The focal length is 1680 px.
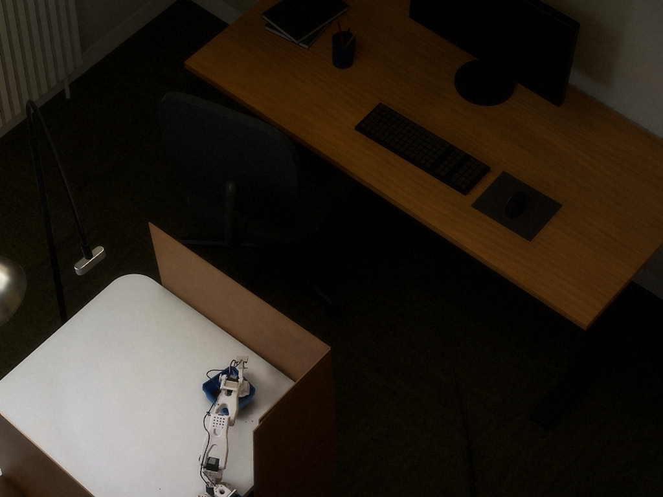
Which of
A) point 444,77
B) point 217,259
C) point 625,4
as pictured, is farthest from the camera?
point 217,259

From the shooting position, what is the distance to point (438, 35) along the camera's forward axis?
558.8cm

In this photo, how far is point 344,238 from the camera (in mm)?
5984

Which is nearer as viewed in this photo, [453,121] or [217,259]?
[453,121]

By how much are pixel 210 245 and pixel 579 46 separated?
145.1 centimetres

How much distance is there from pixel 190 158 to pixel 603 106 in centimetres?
135.3

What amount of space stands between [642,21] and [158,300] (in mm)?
1684

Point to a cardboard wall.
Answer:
[212, 301]

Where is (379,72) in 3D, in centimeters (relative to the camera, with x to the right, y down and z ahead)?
(15.8, -57.4, 548.0)

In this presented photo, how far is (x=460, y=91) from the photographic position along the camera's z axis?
5.429m

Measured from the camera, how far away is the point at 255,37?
556.0 centimetres

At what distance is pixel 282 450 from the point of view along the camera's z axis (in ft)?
14.894

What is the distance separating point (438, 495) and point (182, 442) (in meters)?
1.102

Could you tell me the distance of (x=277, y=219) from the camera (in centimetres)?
525.0

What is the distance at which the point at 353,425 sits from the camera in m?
5.518

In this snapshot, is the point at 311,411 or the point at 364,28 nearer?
the point at 311,411

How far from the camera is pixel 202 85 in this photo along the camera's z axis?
547.1cm

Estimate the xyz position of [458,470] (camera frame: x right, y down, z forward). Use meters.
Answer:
(0.412, 0.718, 5.428)
